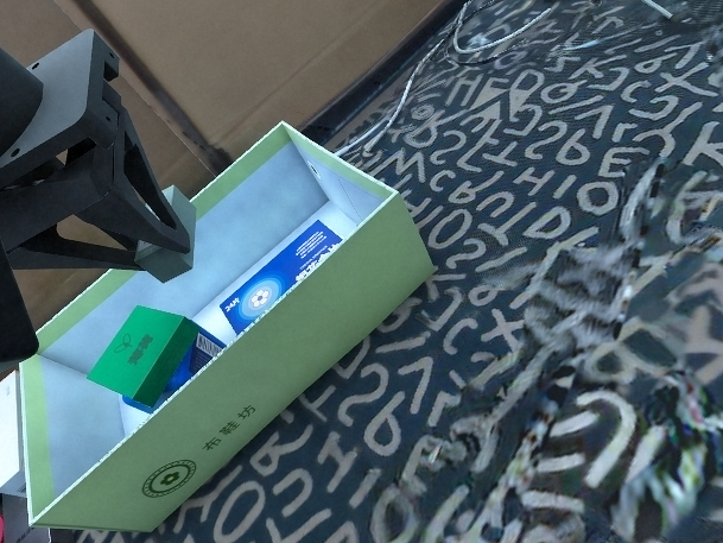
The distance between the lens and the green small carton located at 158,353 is 0.273 m.
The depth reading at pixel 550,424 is 0.229 m.
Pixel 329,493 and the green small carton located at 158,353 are 0.142 m apart.
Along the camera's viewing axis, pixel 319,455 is 0.270 m out.
